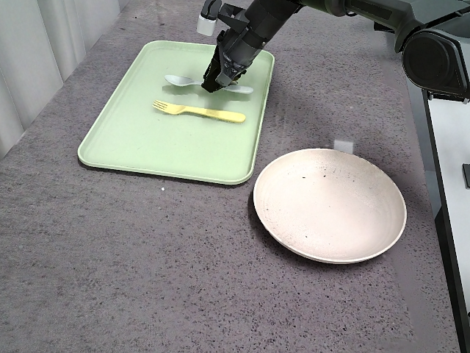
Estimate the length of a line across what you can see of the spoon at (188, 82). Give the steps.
True size: about 6.4 cm
Opposite edges: (165, 79), (201, 84)
Size in pixels = sqrt((201 - 165)^2 + (84 - 79)^2) = 36 px
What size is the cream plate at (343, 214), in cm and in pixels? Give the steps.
True size: about 19.7 cm
Opposite edges: (256, 181), (403, 230)
Size in pixels = sqrt((403 - 256)^2 + (230 - 181)^2) = 155 px
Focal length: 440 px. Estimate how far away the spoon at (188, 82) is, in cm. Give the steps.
Depth = focal length * true size / size in pixels = 440 * 6.4 / 36 = 78.2 cm
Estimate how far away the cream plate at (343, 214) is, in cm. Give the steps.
Depth = focal length * true size / size in pixels = 440 * 19.7 / 155 = 55.9 cm
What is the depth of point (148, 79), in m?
0.814
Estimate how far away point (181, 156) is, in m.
0.666
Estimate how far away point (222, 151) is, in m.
0.676
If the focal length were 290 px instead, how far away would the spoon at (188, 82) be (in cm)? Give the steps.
Depth = focal length * true size / size in pixels = 290 * 6.4 / 36 = 51.6 cm
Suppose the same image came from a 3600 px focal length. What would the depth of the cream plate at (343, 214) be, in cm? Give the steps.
Depth = focal length * true size / size in pixels = 3600 * 19.7 / 155 = 457.5 cm
